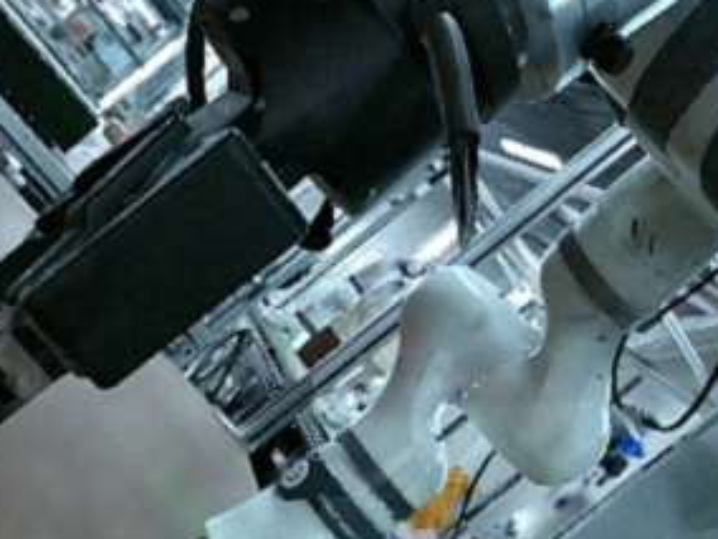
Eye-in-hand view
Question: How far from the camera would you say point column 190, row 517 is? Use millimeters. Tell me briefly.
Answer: About 994 mm.

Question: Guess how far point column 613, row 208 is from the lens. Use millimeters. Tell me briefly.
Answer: I'd estimate 798 mm.

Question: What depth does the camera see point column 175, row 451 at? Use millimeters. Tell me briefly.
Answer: Depth: 1141 mm.

